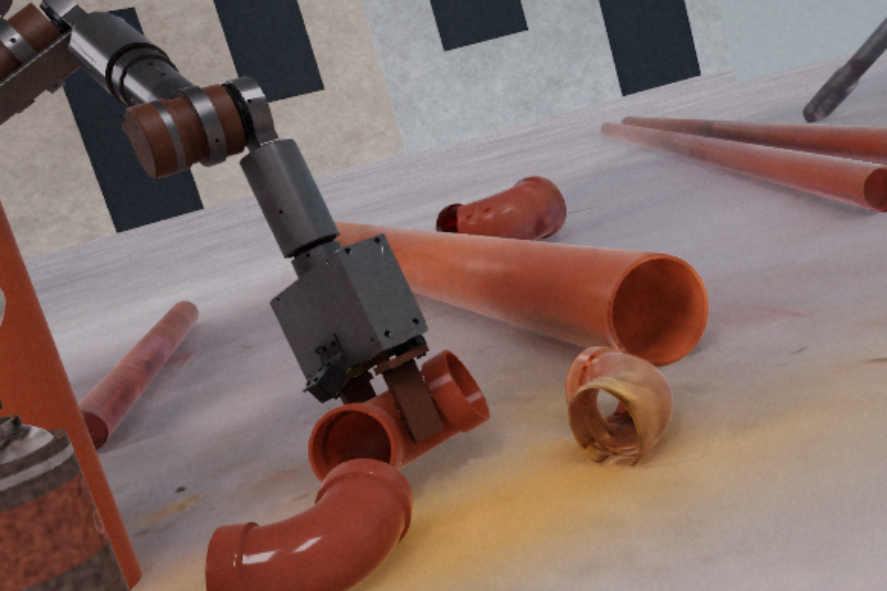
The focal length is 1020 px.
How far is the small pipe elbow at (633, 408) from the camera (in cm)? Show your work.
Actual span ~ 8.1 cm
Edge pixels: (566, 400), (673, 413)
Span in pixels = sqrt((673 - 566)**2 + (413 - 400)**2) = 108 px
Distance from the camera = focal length * actual span / span in pixels = 1020 * 8.1 / 108 = 76.5 cm
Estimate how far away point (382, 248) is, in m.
0.775
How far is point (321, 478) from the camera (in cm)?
77.0
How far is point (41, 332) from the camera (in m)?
0.731
